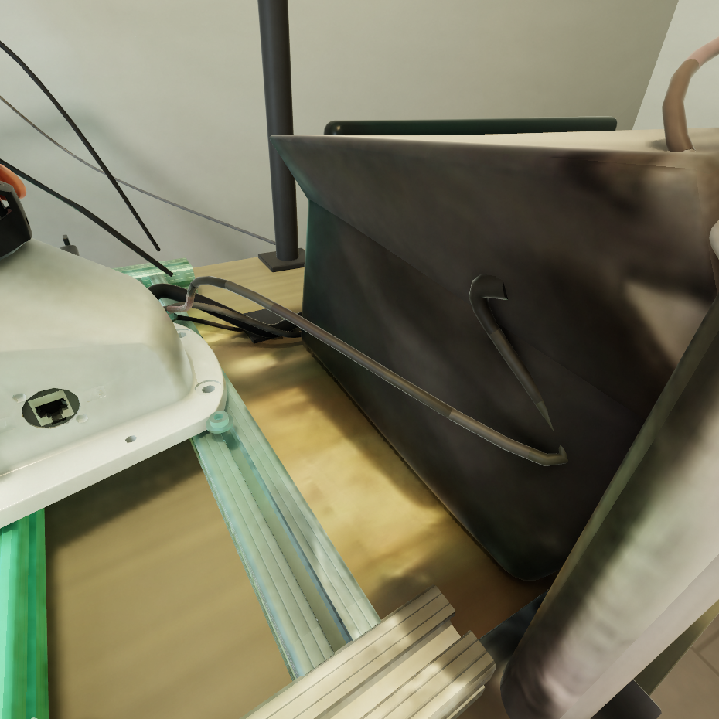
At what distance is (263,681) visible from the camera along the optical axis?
0.183 metres

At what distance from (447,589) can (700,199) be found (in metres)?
0.207

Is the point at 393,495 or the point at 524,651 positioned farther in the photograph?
the point at 393,495

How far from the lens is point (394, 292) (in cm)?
25.2

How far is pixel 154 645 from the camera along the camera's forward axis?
0.194 m

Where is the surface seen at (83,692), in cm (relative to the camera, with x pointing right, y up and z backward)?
(-12.0, -14.5, -17.8)

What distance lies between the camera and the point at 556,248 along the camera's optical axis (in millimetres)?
131

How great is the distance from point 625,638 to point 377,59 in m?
1.302

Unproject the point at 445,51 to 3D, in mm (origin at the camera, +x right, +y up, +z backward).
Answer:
(238, 848, -1156)

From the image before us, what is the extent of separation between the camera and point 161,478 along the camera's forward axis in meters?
0.276

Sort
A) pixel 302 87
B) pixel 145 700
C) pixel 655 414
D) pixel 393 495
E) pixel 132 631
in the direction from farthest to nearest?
pixel 302 87 > pixel 393 495 > pixel 132 631 > pixel 145 700 > pixel 655 414

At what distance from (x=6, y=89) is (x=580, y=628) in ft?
3.962

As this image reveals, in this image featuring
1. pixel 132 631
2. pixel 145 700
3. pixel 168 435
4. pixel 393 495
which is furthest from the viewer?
pixel 393 495

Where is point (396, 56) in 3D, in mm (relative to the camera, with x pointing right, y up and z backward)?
(99, 799, -1109)

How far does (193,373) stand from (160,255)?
3.160 feet

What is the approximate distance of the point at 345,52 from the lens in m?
1.051

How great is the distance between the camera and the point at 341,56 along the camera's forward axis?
105.3cm

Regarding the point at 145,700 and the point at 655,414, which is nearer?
the point at 655,414

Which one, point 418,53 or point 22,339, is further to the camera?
point 418,53

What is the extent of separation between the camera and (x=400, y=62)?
1119 mm

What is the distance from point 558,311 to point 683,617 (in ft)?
0.307

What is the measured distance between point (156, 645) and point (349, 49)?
1.254 meters

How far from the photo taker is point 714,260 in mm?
94
